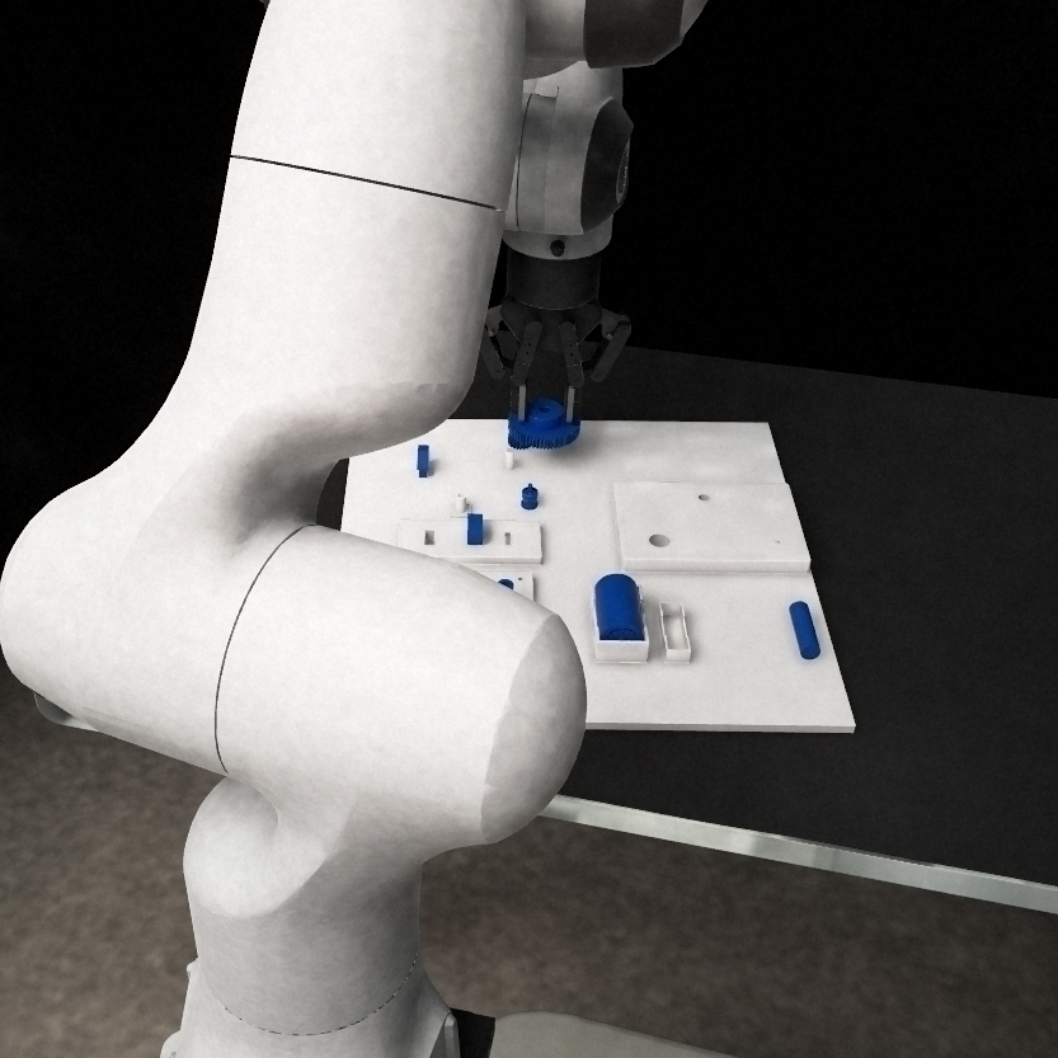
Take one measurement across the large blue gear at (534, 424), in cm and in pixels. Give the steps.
True span ≈ 6.2 cm
Edges: (508, 424), (580, 424)
Apparent span = 580 - 508 = 72 px
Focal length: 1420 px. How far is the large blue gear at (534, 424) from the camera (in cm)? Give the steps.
Distance from the camera = focal length · true span / apparent span = 1420 · 6.2 / 72 = 122.3 cm
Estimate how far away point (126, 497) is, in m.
0.558
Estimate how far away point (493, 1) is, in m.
0.516
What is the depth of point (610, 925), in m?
1.808
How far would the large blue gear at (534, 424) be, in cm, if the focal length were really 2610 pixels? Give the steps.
Distance from the camera = focal length · true span / apparent span = 2610 · 6.2 / 72 = 224.8 cm
